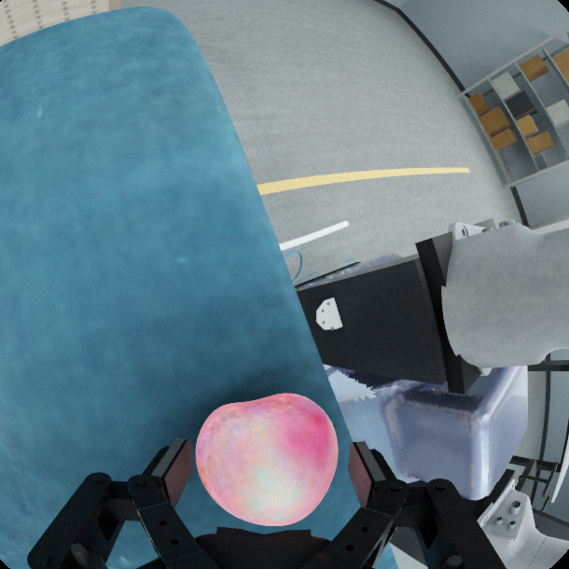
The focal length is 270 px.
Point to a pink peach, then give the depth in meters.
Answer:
(267, 455), 0.097 meters

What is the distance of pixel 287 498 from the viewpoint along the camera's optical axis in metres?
0.092

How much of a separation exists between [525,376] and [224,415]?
0.477 meters

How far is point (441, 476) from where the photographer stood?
31.0cm

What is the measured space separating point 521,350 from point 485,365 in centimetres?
5.9

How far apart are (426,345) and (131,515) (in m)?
0.287

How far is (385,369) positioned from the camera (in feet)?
1.075

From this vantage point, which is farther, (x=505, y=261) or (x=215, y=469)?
(x=505, y=261)

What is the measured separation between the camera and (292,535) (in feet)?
0.202

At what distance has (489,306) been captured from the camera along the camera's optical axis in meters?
0.194

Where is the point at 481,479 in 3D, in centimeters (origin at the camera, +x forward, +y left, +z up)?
(24.7, -28.6, -28.3)

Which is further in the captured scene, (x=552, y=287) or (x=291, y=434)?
(x=552, y=287)

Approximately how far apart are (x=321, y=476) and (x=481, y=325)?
0.198 metres

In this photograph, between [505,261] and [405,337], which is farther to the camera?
[405,337]

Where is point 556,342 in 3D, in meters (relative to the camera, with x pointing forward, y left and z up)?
(0.146, -0.234, -0.051)

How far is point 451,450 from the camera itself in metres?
0.288

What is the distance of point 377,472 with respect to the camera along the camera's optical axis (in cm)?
9.3

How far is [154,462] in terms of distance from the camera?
0.100m
